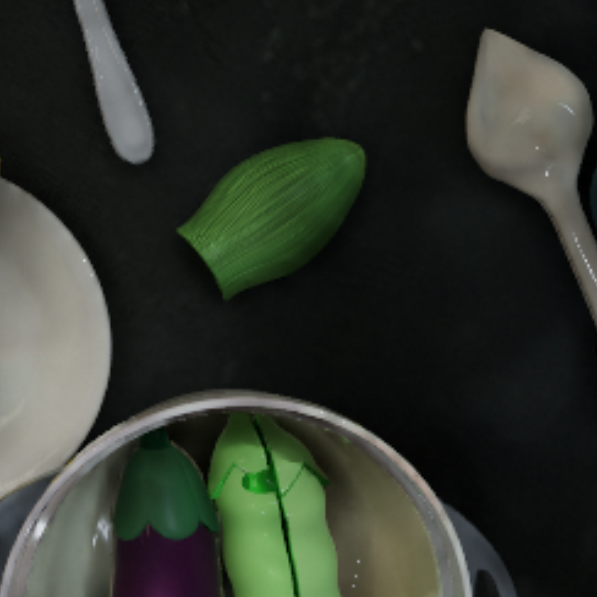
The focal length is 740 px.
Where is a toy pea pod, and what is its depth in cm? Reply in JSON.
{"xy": [272, 495], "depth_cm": 20.5}
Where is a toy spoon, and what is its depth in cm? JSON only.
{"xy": [541, 108], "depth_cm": 20.9}
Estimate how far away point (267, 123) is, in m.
0.219
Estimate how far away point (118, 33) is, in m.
0.212
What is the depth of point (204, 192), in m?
0.221
